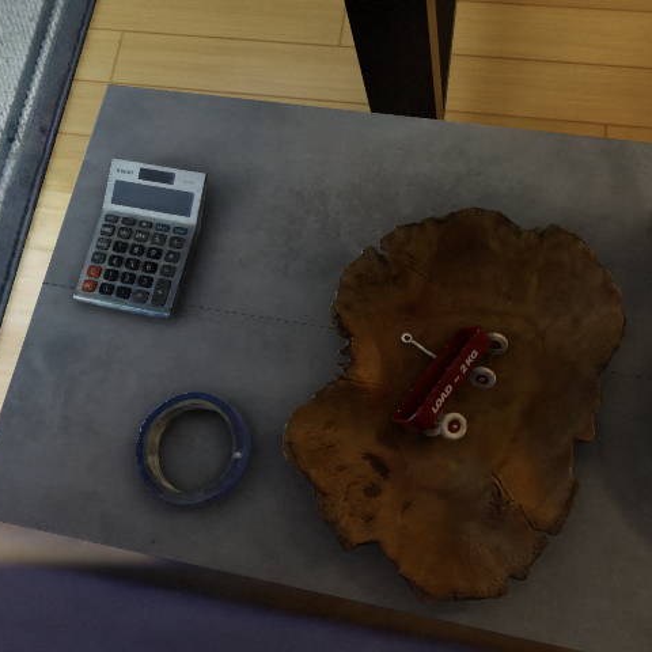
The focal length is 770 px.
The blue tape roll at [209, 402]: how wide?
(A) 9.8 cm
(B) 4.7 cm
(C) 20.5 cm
(A)
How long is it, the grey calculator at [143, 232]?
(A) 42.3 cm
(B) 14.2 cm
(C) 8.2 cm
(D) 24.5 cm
(B)
